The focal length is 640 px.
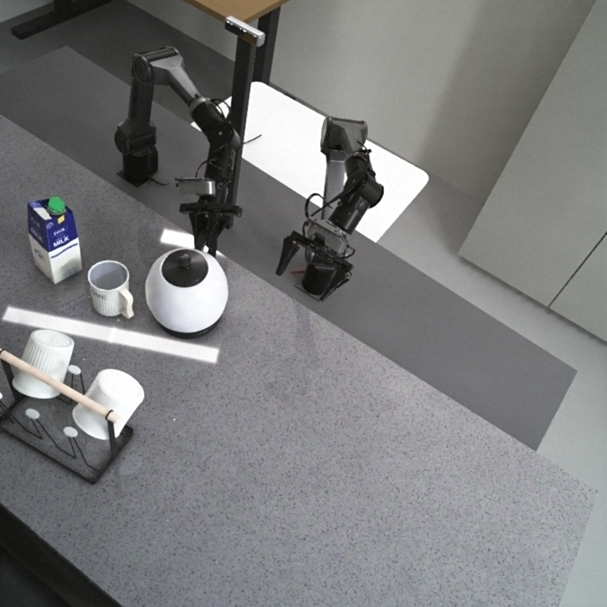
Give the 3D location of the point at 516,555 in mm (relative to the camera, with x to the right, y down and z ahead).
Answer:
(406, 480, 1214)

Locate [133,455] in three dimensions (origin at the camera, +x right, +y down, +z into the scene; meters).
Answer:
(-0.321, 0.287, 1.199)

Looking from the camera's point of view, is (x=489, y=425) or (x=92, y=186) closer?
(x=489, y=425)

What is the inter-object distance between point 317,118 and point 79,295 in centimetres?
104.8

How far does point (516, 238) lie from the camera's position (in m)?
2.612

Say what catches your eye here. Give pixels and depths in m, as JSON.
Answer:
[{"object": "white cup", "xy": [115, 289], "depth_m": 1.306}, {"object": "black wire cup rack", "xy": [83, 400], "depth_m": 1.057}, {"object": "kettle", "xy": [199, 302], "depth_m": 1.274}]

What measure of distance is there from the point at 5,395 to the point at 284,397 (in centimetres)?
54.5

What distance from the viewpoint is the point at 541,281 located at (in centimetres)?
267.4

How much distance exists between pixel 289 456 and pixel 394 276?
64.3 cm

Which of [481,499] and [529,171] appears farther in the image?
[529,171]

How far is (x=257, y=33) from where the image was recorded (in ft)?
4.124

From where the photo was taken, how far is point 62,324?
1.346 metres

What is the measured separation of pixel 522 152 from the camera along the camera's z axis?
2369 mm

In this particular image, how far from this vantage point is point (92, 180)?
1.619 metres

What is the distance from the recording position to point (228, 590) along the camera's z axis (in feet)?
3.560

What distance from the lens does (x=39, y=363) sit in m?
1.120

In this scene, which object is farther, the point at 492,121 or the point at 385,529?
the point at 492,121

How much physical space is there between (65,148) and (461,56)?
1.804 meters
